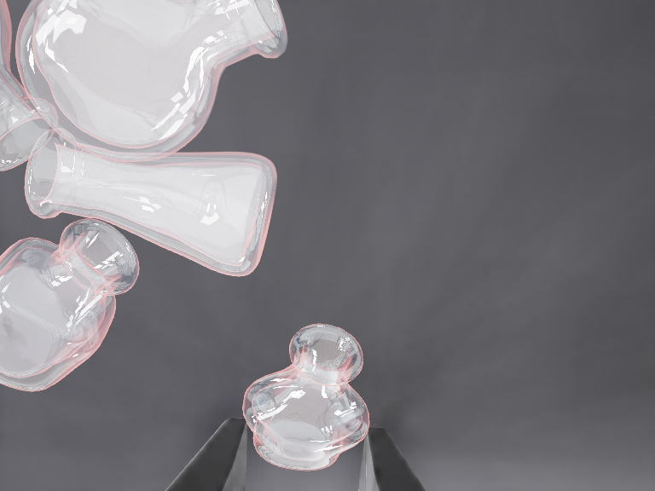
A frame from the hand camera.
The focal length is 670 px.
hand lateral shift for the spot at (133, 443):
30 millimeters left
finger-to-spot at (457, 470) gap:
29 millimeters
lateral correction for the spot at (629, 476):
Right
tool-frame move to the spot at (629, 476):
57 millimeters right, 11 millimeters down, 6 millimeters forward
